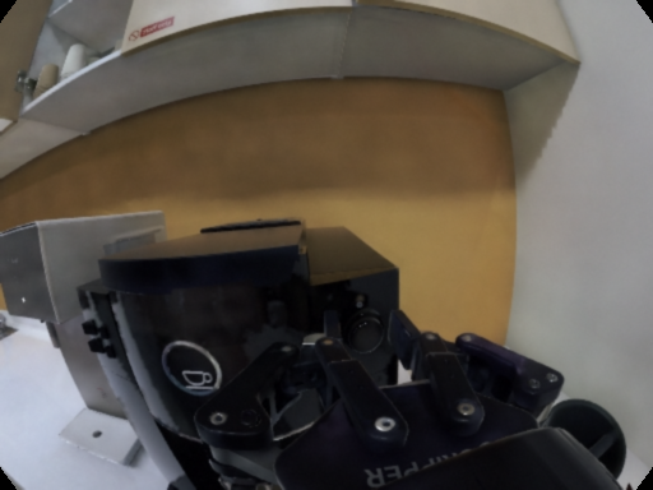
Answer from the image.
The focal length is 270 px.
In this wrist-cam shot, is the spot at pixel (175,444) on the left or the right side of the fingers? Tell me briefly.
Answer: Left!
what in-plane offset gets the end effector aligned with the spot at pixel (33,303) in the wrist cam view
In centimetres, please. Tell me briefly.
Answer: Correction is 41.1cm left and 3.4cm down.
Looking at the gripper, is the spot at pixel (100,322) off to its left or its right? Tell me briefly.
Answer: It's left for the spot at pixel (100,322).
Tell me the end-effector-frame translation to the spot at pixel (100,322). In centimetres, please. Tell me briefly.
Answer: It's 20.6cm left, 1.2cm down and 0.6cm forward.
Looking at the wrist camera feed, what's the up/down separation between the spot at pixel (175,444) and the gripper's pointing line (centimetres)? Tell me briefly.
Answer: It's 14.9cm down.
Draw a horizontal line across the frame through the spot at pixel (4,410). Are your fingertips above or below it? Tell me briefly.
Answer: In the frame, the fingertips are above the spot at pixel (4,410).
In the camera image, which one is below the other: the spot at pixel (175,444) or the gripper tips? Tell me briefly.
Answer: The spot at pixel (175,444) appears below the gripper tips in the camera image.
